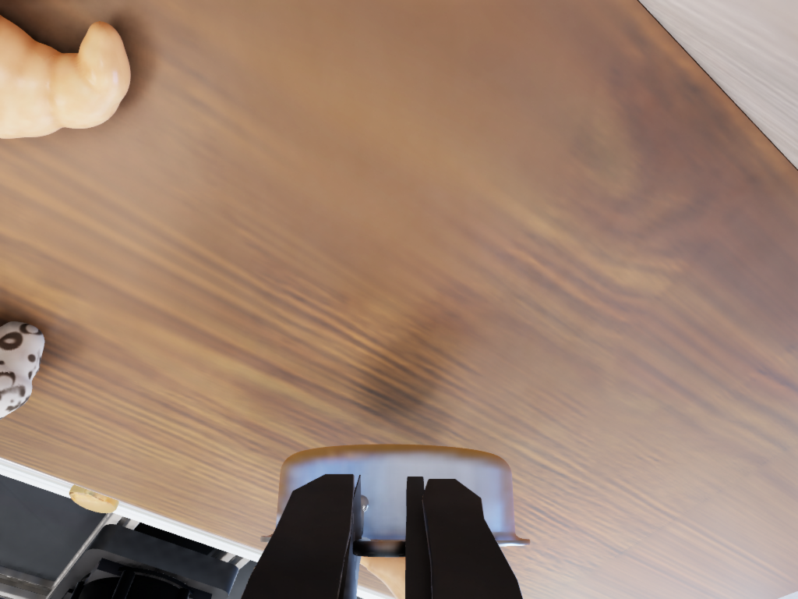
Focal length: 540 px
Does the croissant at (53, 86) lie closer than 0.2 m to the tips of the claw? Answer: yes
